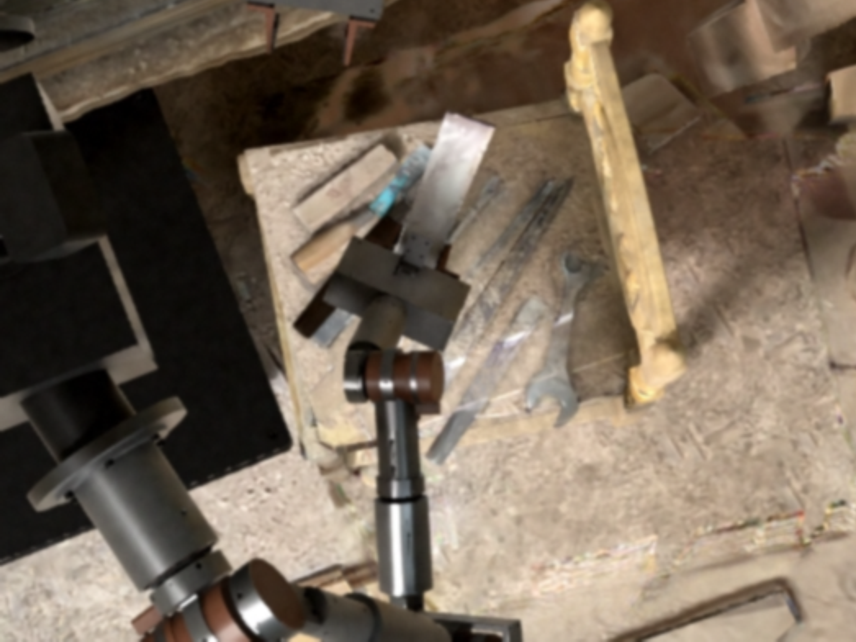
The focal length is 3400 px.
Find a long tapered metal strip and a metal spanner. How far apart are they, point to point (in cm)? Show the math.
Long tapered metal strip: at (460, 349), depth ≈ 398.3 cm
Metal spanner: at (568, 400), depth ≈ 398.4 cm
Gap across the image ≈ 14.0 cm
Depth gap = 398.4 - 398.3 = 0.1 cm
Straight-line distance = sqrt(gap across the image^2 + depth gap^2) = sqrt(14.0^2 + 0.1^2) = 14.0 cm
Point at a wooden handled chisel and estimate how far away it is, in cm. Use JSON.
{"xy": [305, 259], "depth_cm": 396.0}
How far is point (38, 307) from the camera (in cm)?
324.9
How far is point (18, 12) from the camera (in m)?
3.742
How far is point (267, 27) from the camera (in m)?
3.518
